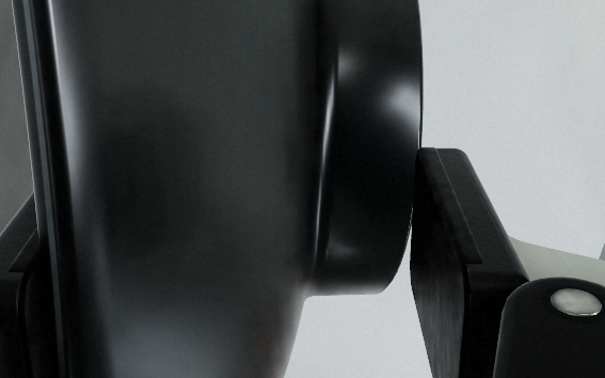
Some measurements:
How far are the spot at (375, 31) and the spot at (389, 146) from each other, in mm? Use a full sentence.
The segment joining the spot at (375, 31) and the spot at (389, 146) has a length of 21 mm.
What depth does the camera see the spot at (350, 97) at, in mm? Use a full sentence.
The camera is separated from the spot at (350, 97) by 146 mm.
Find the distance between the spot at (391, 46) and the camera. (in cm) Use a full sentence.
The distance between the lens and the spot at (391, 46) is 14.7 cm.
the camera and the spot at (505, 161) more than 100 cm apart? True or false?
False
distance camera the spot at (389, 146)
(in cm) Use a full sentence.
The distance between the lens and the spot at (389, 146) is 14.9 cm.
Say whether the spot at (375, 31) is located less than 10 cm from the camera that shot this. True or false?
False
